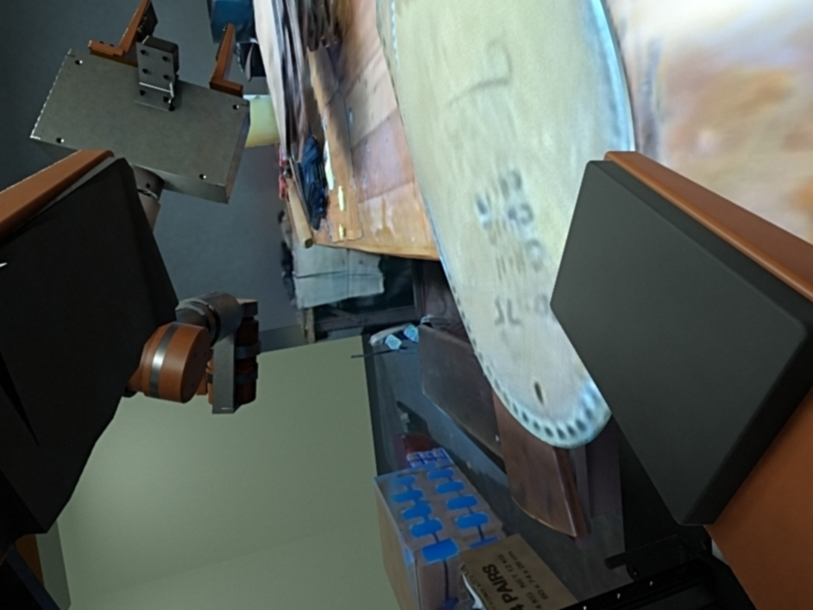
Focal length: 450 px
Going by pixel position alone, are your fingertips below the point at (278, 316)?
No
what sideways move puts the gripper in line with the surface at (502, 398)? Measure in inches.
Right by 2.5 inches
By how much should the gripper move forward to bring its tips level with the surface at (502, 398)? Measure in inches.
3.3 inches
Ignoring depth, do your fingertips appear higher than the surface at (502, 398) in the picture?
Yes
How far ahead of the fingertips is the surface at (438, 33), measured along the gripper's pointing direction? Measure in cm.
18.8 centimetres
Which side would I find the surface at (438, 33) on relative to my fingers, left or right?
Right
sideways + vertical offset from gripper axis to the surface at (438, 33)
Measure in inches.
Right by 1.5 inches / up by 0.4 inches
